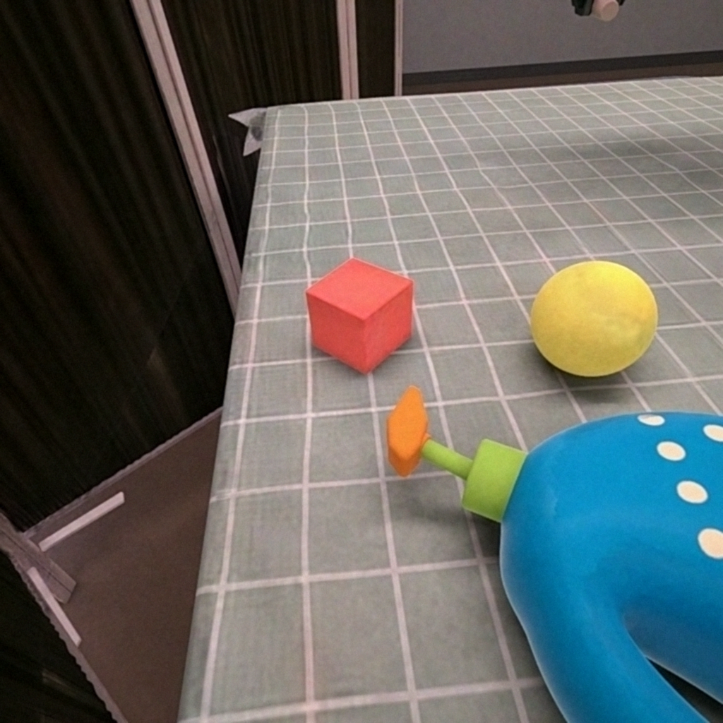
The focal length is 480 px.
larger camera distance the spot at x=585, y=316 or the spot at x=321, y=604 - the spot at x=585, y=316
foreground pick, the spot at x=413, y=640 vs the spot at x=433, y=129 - the spot at x=413, y=640
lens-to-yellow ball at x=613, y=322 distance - 0.24 m
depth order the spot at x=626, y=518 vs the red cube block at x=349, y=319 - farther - the red cube block at x=349, y=319
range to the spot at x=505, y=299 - 0.35 m
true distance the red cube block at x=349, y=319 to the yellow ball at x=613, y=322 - 0.14 m
